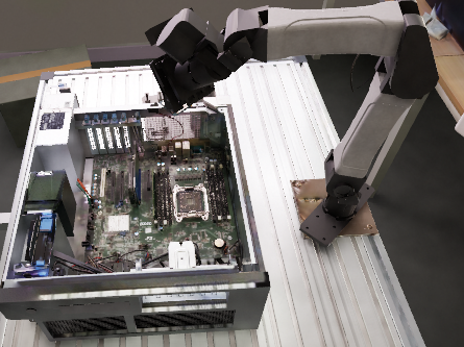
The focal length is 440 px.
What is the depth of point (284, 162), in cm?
106.9
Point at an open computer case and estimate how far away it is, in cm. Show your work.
Pixel: (181, 257)
Opposite edges: (17, 209), (256, 227)
Apparent span = sqrt((256 - 17)**2 + (227 - 209)**2) = 240 px
Real span ~ 42.7 cm
Depth = focal length * real span / apparent span = 440 * 42.7 / 240 = 78.3 cm
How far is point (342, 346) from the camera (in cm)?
78.6
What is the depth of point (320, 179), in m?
1.013
